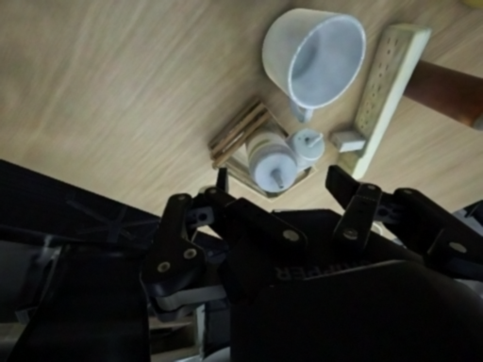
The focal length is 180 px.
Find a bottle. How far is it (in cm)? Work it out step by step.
Location: (267, 138)
Opposite edges: (247, 159), (286, 144)
Size in pixels = sqrt((286 - 247)**2 + (159 - 144)**2) = 42 px
True size ~ 4.1 cm
Depth = focal length * true size / size in pixels = 180 * 4.1 / 42 = 17.6 cm
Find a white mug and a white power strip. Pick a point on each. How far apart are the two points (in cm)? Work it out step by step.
White mug: pixel (324, 49), depth ~ 22.0 cm
White power strip: pixel (409, 40), depth ~ 22.0 cm
Offset across the image ~ 10.2 cm
Depth offset = 22.0 - 22.0 = 0.0 cm
Total distance = sqrt(offset across the image**2 + depth offset**2) = sqrt(10.2**2 + 0.0**2) = 10.2 cm
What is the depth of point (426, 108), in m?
0.38
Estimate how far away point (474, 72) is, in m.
0.34
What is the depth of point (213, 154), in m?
0.28
